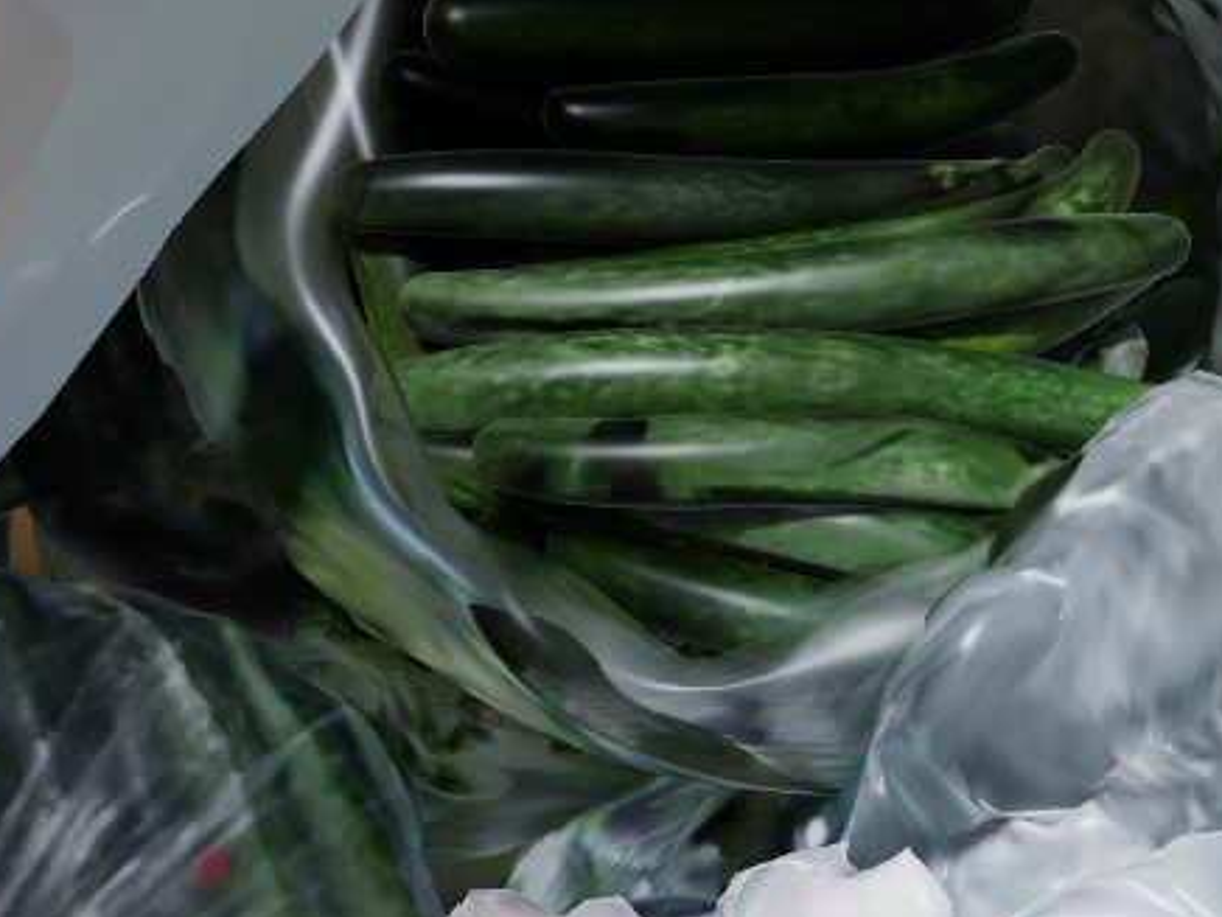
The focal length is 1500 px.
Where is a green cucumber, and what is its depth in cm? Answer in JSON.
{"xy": [990, 279], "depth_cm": 58.3}
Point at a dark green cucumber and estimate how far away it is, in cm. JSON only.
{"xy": [948, 88], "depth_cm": 66.6}
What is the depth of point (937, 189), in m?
0.65
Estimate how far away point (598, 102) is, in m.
0.59
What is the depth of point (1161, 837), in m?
0.54
